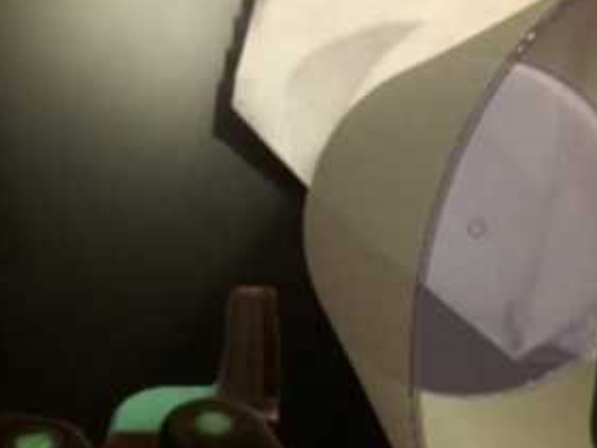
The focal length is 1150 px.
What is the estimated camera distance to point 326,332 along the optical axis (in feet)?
1.76

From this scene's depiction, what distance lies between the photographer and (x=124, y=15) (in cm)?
51.3

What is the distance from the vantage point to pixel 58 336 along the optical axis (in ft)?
1.68

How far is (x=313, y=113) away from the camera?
1.656ft

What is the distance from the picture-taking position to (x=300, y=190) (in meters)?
0.53

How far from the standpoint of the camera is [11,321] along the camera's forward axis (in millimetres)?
506

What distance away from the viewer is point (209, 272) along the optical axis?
0.52 m

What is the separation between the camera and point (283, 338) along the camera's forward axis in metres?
0.53

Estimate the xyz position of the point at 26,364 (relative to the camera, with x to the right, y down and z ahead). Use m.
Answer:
(-0.120, 0.062, 0.508)

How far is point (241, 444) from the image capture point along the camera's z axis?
4.66 inches

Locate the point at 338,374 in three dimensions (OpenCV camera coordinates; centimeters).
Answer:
(1.8, 6.8, 53.8)
